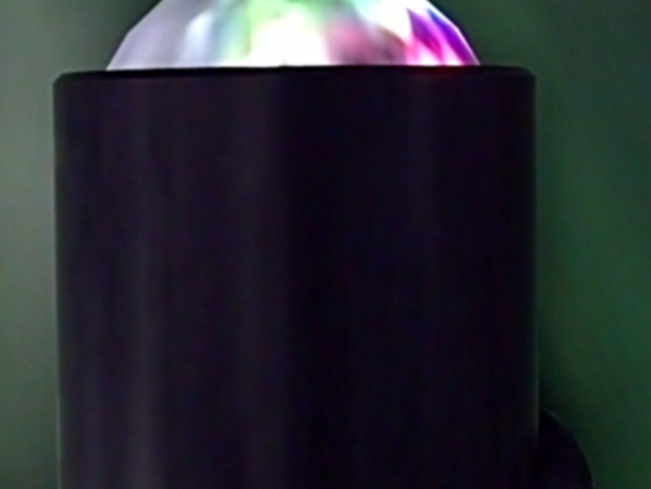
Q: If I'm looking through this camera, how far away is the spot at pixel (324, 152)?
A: Around 10.2 cm.
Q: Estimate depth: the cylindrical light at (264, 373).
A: Roughly 10.4 cm.
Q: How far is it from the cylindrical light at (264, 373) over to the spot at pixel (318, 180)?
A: Somewhere around 1.5 cm.
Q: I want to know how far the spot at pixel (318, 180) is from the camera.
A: 10.2 cm or so.
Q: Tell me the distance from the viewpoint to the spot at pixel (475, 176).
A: Looks like 10.8 cm.
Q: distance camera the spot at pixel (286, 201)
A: Estimated at 10.2 cm.
